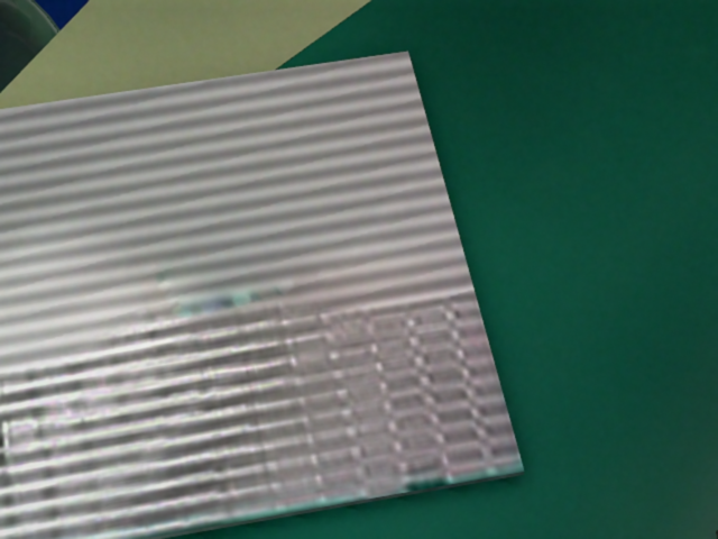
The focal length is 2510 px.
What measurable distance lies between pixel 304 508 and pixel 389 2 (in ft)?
0.418

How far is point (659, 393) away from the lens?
518 millimetres

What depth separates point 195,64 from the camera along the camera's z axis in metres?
0.554

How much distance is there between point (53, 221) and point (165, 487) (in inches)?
2.62

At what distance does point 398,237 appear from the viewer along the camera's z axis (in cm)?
53.1

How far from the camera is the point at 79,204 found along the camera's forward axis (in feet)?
1.746

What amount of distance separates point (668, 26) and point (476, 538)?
0.441 ft

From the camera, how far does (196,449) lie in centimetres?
50.4

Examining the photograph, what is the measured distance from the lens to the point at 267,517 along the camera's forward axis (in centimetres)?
49.8

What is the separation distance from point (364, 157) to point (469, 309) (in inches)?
1.69

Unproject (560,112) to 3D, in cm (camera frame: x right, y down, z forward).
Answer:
(4.4, -3.4, 55.2)

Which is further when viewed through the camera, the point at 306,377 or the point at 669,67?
the point at 669,67

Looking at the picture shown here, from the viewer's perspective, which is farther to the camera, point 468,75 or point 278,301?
point 468,75

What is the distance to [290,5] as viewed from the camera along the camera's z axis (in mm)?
564

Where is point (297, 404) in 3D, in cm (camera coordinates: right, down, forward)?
(-1.2, 2.7, 51.0)

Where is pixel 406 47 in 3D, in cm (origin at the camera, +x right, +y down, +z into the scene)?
(1.1, -4.9, 55.9)

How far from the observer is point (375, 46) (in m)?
0.559

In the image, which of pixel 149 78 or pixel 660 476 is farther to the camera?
pixel 149 78

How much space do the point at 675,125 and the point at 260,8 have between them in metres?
0.096

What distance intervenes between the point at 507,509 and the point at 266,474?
4.9 cm

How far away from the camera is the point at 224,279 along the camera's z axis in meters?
0.525
